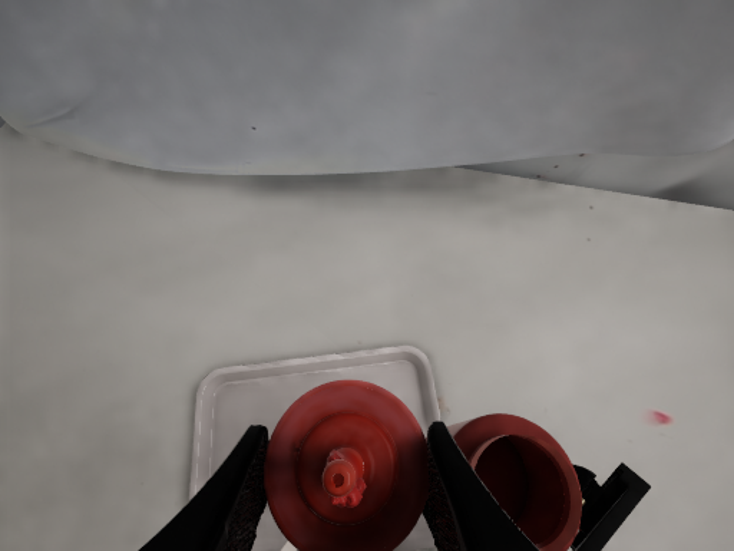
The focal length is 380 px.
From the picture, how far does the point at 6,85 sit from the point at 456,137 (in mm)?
587

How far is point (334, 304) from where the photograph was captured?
0.467 metres

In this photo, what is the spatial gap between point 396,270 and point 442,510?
390 mm

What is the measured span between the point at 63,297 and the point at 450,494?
56.1 centimetres

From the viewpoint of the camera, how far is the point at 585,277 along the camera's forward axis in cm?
47.5

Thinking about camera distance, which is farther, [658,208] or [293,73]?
[658,208]

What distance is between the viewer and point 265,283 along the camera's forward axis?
1.580ft

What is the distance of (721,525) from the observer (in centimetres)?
36.2

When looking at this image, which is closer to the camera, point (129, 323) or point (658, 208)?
point (129, 323)

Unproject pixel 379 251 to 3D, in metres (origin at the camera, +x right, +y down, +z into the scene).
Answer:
(0.016, -0.031, 0.497)

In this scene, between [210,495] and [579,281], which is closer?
[210,495]

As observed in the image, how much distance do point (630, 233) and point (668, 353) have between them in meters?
0.161

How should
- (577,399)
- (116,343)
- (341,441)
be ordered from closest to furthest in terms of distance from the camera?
1. (341,441)
2. (577,399)
3. (116,343)

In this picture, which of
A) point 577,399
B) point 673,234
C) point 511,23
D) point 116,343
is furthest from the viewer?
point 673,234

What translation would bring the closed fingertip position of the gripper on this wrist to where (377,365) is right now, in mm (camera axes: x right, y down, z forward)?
(18, 46, 305)

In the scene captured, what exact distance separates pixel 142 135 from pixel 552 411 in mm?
604

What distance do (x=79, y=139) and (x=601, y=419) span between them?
76.5 cm

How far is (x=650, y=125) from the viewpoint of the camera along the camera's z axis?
1.080 ft

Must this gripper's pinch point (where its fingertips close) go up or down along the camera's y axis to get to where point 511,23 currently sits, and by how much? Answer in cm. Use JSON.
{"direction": "up", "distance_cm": 24.8}

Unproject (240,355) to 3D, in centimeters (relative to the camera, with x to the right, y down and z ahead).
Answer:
(-14.9, 9.3, 44.3)

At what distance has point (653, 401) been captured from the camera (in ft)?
1.348

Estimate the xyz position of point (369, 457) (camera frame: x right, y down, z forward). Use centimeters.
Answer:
(0.1, 5.5, 11.4)

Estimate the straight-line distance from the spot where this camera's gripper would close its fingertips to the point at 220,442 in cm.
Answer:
33.5

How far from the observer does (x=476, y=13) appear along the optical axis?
0.932 feet

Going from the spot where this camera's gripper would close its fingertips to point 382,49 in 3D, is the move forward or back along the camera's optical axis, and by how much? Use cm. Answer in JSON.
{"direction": "forward", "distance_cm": 19.5}

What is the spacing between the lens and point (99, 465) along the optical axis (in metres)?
0.397

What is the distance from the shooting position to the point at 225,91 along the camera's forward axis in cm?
40.9
